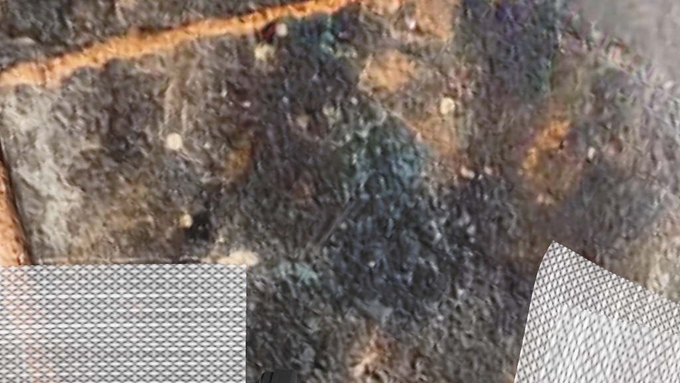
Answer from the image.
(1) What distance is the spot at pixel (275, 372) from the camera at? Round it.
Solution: 15 cm
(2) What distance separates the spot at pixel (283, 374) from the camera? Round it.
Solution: 15 cm
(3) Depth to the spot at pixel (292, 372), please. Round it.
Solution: 15 cm
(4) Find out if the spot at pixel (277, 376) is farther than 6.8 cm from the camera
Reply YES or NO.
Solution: YES
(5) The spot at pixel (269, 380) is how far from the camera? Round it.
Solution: 15 cm
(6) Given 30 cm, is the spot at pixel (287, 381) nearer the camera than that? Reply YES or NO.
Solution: YES
